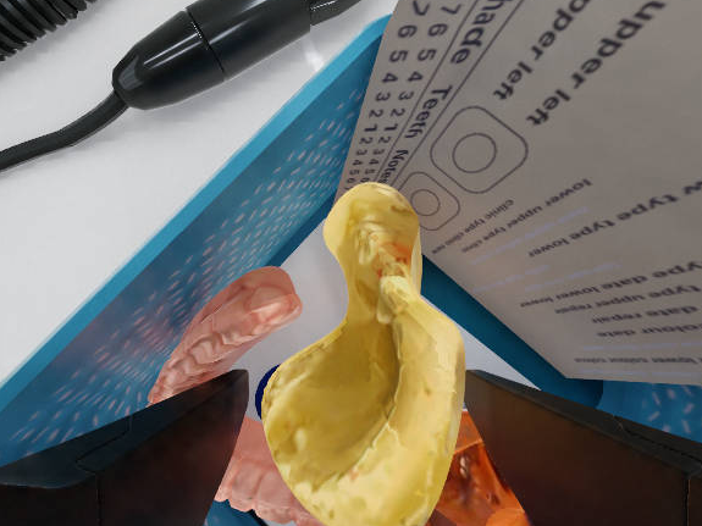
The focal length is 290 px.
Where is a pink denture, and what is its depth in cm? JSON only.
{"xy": [270, 291], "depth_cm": 6.9}
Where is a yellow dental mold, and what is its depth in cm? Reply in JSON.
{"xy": [388, 432], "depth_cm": 6.1}
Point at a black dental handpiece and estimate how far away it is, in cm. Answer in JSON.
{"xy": [220, 39], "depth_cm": 10.9}
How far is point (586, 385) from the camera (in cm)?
10.9
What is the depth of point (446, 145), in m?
0.077
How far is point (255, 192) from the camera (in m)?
0.065
